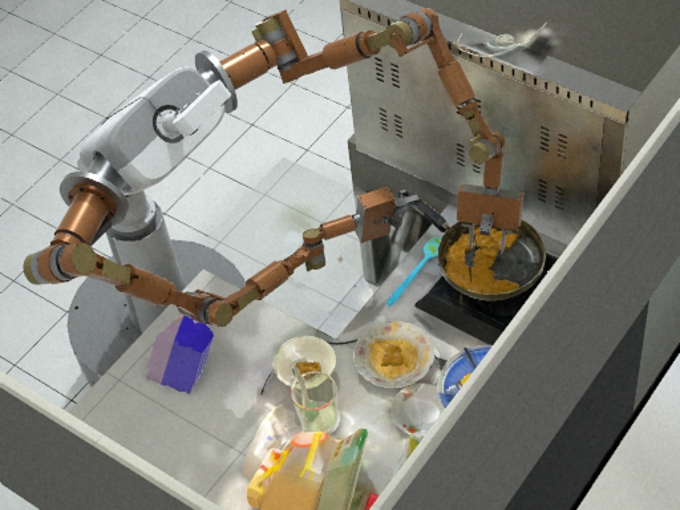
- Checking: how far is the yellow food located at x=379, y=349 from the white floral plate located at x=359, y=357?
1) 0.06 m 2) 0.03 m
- 1
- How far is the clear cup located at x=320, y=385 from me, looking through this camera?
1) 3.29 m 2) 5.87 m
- 1
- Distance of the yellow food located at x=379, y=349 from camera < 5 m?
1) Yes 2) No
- 1
